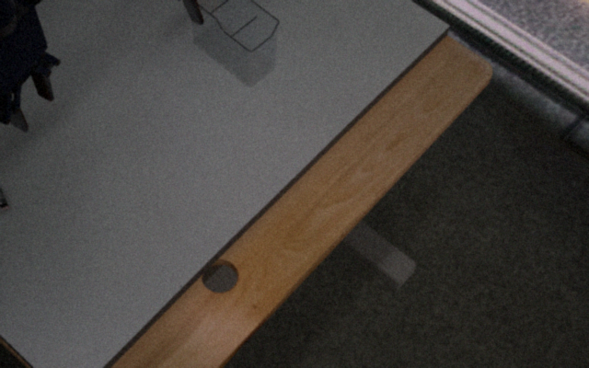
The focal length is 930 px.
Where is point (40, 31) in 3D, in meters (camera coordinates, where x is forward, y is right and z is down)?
(1.089, -0.297, -0.179)

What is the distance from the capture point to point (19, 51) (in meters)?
1.068

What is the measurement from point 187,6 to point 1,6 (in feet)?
1.217

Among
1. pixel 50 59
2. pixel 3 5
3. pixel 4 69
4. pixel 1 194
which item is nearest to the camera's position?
pixel 3 5

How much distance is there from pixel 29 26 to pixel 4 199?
29.1cm

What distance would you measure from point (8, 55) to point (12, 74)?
33 mm

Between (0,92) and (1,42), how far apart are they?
0.083 meters

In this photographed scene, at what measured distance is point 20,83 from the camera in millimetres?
1108

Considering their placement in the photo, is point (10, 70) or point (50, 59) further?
point (50, 59)

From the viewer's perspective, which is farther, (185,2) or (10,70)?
(185,2)

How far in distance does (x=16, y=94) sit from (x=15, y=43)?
0.085 meters

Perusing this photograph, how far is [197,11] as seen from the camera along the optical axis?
1311 millimetres

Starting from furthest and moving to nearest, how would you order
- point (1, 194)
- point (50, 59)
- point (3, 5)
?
point (1, 194)
point (50, 59)
point (3, 5)

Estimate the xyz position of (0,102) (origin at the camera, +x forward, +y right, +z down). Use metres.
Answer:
(1.137, -0.360, -0.100)

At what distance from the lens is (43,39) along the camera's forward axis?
3.619 feet

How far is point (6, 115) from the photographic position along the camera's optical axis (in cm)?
112.1

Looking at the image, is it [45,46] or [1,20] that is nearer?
[1,20]

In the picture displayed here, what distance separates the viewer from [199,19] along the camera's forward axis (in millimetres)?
1320

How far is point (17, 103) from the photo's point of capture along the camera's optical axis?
112.9 centimetres

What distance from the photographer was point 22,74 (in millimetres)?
1098

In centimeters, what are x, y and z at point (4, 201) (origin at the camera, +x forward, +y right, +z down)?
(125.1, -39.1, 2.3)

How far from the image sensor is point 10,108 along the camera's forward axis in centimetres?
112.2

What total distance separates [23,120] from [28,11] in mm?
176
